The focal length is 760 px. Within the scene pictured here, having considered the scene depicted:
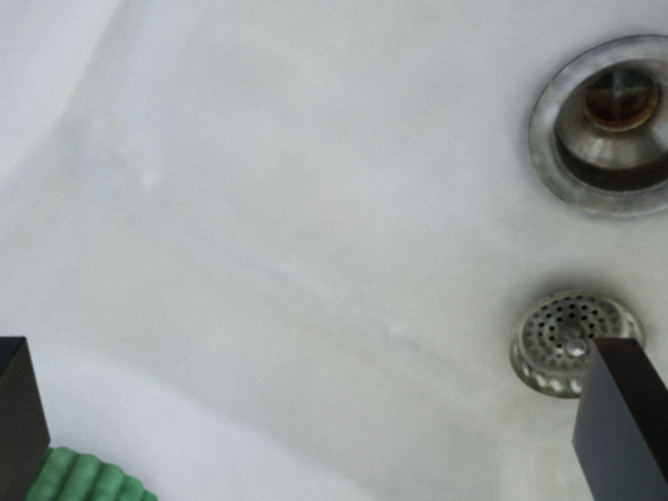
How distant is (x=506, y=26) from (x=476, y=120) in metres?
0.06

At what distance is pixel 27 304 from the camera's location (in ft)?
1.27

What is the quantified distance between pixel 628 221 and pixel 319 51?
0.21m

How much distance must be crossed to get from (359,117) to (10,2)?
23.9cm

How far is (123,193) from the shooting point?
46.8cm

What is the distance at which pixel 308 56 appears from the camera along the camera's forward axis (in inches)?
16.34

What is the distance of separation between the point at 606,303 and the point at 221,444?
0.822ft

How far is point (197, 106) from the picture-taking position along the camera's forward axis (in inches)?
17.39

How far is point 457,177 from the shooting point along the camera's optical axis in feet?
1.48

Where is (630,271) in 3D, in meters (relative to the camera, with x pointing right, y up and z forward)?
(0.186, -0.013, 0.473)

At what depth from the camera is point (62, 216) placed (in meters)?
0.43

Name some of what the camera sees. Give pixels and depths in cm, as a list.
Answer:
- steel sink strainer [577, 328]: 48.3 cm

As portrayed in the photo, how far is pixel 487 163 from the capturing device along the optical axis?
444 mm

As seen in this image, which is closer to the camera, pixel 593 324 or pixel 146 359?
pixel 146 359

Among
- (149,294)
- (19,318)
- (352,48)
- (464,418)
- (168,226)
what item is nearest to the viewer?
(19,318)

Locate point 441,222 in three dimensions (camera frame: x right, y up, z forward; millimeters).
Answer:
(67, 17, 470)

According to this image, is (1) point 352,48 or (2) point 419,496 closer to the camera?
(1) point 352,48

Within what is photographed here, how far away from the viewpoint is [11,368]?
0.354 ft
